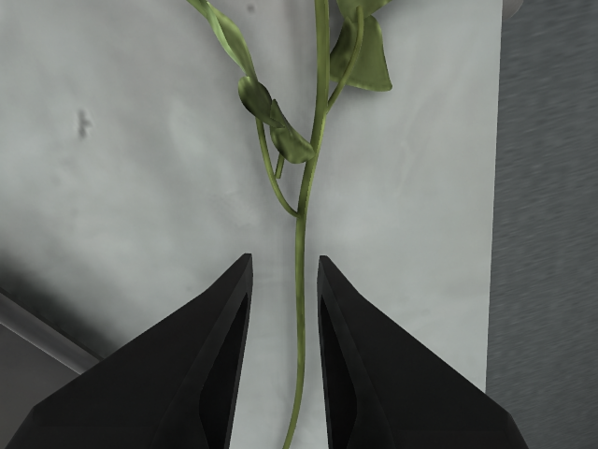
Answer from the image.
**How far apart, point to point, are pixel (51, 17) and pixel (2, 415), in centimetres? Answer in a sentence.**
A straight line from pixel (51, 17) to pixel (2, 415) would be 18.5 centimetres long.

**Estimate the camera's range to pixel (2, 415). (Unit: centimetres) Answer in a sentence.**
Pixel (2, 415) appears at a camera distance of 15.0 centimetres.

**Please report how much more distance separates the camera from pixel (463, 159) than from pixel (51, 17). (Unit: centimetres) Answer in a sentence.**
With pixel (51, 17) set to zero depth, pixel (463, 159) sits at 3.7 centimetres.

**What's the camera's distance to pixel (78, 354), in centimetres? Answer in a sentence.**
In camera coordinates, pixel (78, 354) has a depth of 12.1 centimetres.

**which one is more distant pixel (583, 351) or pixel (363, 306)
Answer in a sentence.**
Between pixel (583, 351) and pixel (363, 306), the one lying at greater depth is pixel (583, 351).

